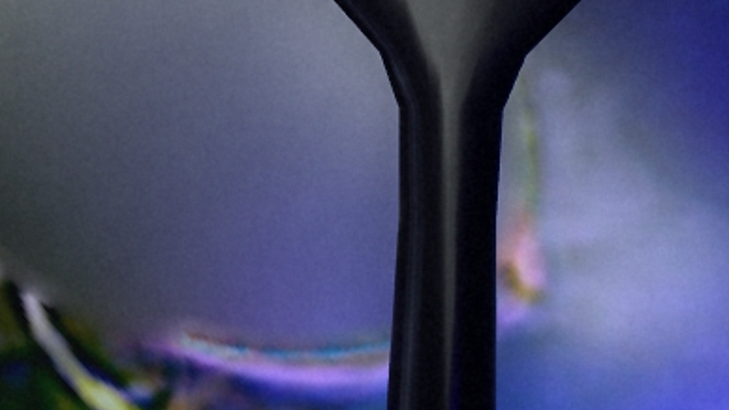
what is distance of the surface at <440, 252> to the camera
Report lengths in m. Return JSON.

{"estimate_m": 0.094}

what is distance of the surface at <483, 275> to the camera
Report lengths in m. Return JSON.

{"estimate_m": 0.096}

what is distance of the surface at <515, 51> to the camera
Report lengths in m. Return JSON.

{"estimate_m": 0.092}

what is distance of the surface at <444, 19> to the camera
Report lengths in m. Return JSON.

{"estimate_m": 0.091}

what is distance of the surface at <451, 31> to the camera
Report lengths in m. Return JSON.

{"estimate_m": 0.091}

